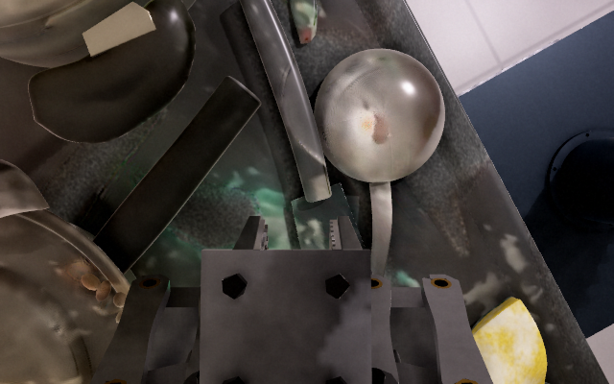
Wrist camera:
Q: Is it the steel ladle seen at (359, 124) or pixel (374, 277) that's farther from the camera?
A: The steel ladle seen at (359, 124).
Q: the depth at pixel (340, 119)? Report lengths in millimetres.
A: About 312 mm.
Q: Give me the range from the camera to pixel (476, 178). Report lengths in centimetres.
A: About 33.8 cm.
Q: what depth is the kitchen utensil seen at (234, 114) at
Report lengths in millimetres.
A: About 273 mm.
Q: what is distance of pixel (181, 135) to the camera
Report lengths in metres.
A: About 0.278 m.
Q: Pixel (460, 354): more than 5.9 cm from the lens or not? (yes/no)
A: Yes.
